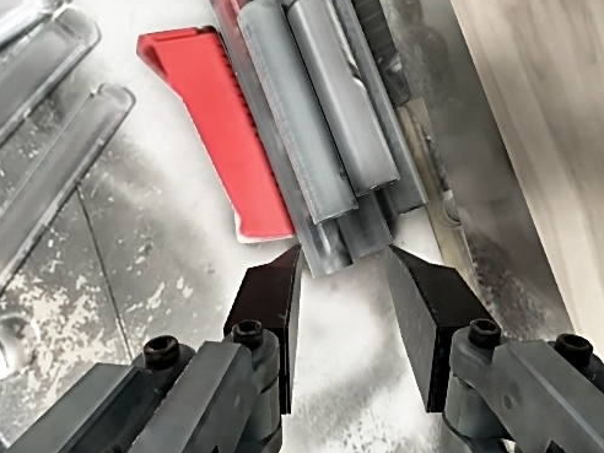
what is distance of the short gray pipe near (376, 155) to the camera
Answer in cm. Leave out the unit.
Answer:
17.1
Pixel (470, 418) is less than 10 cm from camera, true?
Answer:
Yes
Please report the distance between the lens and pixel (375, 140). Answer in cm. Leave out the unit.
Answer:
17.2
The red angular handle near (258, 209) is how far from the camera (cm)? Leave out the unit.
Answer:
19.5
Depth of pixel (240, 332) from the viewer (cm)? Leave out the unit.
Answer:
6.5
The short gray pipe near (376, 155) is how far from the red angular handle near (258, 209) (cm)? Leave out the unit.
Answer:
6.3
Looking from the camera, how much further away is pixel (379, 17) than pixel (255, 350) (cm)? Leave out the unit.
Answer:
14.1
